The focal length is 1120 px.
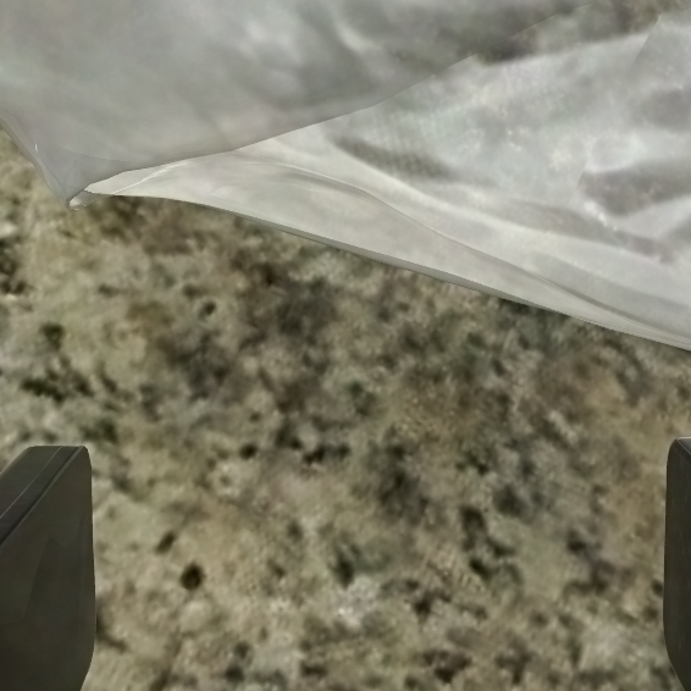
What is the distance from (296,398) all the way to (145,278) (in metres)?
0.049

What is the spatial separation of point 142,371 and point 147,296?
1.9 centimetres

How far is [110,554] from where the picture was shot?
27.2cm

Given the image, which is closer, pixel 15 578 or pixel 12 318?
pixel 15 578

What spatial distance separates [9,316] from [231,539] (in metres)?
0.077

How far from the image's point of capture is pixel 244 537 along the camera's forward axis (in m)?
0.277

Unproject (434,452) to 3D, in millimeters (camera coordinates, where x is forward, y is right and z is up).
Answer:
(287, 22, -27)

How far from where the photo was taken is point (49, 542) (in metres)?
0.093

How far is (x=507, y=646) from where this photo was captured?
282 mm

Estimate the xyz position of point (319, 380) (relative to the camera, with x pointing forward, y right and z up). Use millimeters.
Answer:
(286, -7, -9)

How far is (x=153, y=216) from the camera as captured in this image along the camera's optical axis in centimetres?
28.6

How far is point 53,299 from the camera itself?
0.915 ft

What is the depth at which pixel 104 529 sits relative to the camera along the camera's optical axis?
27.3 centimetres

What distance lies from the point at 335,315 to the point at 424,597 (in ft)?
0.239

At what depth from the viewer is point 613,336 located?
299mm

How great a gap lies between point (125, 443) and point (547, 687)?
11.9 centimetres

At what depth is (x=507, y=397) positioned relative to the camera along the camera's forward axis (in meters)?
0.292

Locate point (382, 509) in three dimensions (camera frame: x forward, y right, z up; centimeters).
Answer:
(28.3, 0.9, -4.0)

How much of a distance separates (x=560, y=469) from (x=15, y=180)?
158 millimetres
